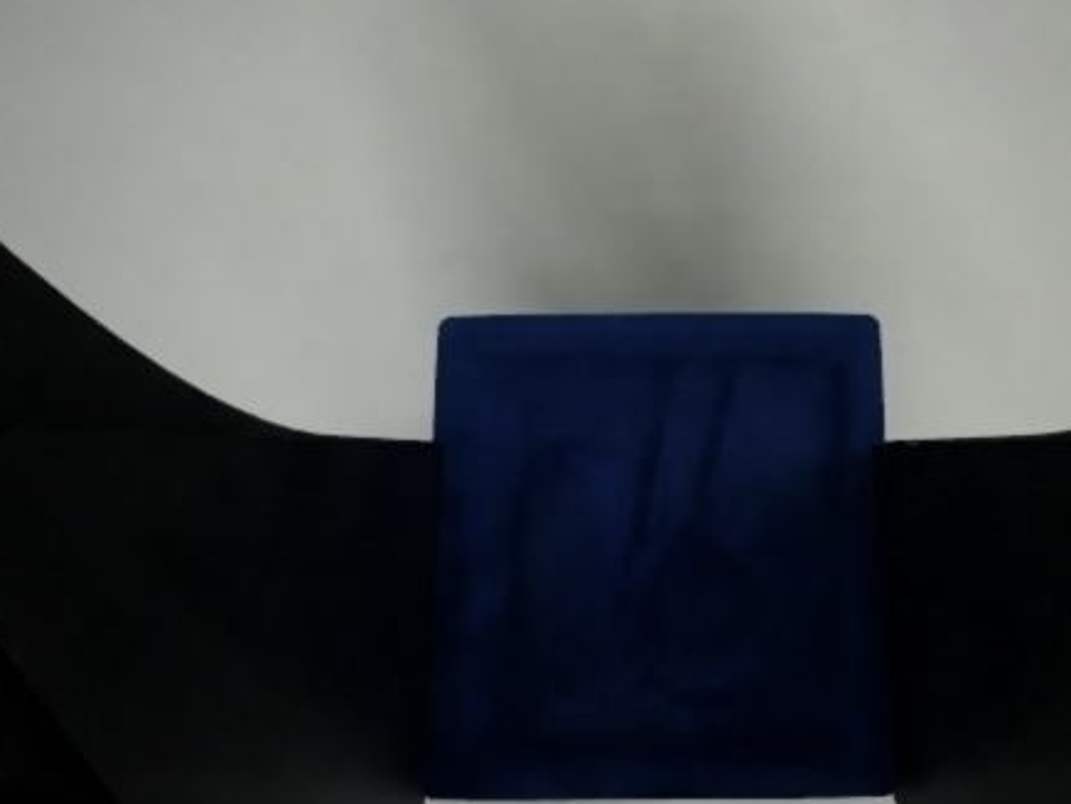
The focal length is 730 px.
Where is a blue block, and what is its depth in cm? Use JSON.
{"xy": [735, 527], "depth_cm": 8.3}
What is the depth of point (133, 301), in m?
0.21
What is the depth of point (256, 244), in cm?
21.1
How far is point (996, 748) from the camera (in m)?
0.06
